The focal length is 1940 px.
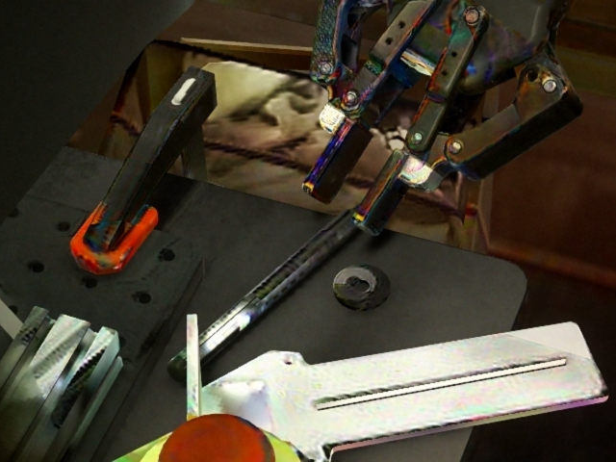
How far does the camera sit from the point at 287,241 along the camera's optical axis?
0.865 metres

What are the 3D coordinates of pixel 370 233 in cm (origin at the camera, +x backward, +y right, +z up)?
(-84.9, 2.7, -0.1)

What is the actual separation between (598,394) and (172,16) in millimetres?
310

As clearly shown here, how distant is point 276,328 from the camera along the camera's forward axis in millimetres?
832

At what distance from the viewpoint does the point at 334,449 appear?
0.787m

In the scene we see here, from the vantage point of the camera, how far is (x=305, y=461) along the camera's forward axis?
0.723 metres

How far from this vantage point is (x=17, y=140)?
19.30 inches

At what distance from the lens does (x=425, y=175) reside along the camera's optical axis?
83.4 cm

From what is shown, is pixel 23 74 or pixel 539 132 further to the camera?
pixel 539 132

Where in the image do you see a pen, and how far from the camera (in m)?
(248,308), 0.827 m

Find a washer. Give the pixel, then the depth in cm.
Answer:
(367, 276), 84.7 cm

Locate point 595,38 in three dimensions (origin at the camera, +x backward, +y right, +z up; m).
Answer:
(-0.928, 0.137, 0.091)

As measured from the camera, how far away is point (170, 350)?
82.6cm

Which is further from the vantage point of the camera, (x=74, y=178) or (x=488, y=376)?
(x=74, y=178)

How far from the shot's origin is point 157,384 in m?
0.814

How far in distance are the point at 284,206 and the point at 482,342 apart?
11.9cm

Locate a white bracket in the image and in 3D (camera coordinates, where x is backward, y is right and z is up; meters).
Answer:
[255,394], at (-0.803, -0.022, -0.067)

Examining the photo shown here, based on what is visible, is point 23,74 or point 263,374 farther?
point 263,374

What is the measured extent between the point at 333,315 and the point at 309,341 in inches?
0.69

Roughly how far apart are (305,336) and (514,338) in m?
0.088
